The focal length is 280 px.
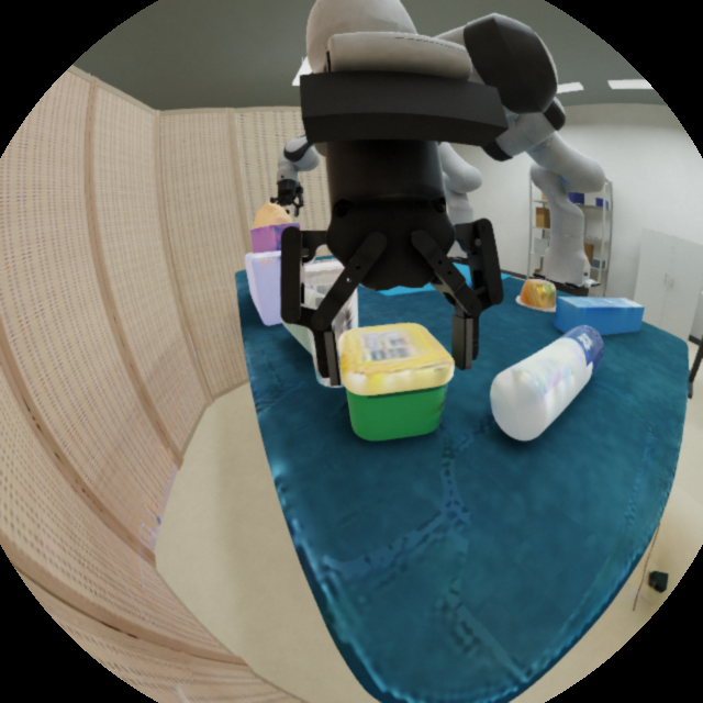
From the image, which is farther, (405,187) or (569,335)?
(569,335)

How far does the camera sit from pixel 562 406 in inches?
6.07

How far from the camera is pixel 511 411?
0.541 feet

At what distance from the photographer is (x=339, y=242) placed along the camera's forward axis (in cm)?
15.5

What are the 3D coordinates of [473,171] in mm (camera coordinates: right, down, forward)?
(462, -677, 818)

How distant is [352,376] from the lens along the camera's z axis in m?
0.16

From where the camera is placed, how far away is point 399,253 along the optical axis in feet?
0.52

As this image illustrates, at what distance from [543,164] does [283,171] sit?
3.026 ft

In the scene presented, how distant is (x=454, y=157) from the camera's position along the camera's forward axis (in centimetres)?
83.9

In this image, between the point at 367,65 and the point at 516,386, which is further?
the point at 516,386

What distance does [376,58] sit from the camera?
6.6cm

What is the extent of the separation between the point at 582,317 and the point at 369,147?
0.37 meters

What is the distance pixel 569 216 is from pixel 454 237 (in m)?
0.73

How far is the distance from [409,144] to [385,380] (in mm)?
135

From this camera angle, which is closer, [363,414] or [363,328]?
[363,414]

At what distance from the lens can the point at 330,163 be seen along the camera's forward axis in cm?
13.9

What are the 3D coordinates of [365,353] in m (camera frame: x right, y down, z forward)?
(0.009, 0.001, 0.185)
